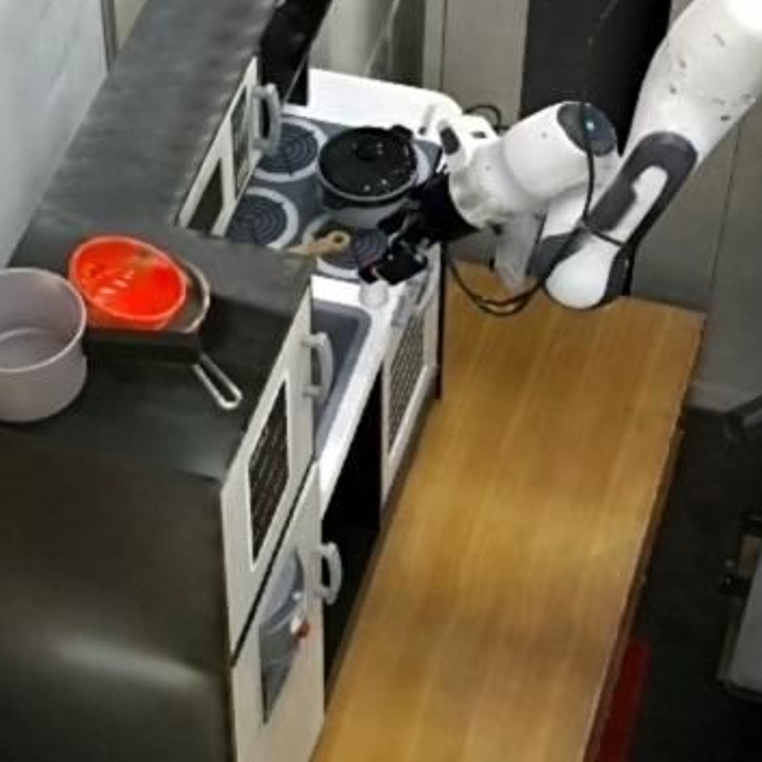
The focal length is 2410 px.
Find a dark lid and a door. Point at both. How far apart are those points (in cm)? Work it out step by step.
Dark lid: pixel (381, 171), depth ≈ 287.1 cm
Door: pixel (251, 478), depth ≈ 231.6 cm
Difference in the image plane ≈ 36.7 cm
Depth difference = 287.1 − 231.6 = 55.5 cm
Total distance = √(difference in the image plane² + depth difference²) = √(36.7² + 55.5²) = 66.5 cm
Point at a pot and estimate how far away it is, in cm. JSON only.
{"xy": [20, 309], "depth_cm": 231.0}
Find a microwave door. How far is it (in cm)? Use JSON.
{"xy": [212, 201], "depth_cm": 256.5}
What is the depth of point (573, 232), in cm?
251.3
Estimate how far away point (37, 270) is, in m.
2.272
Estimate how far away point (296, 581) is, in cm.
253.4
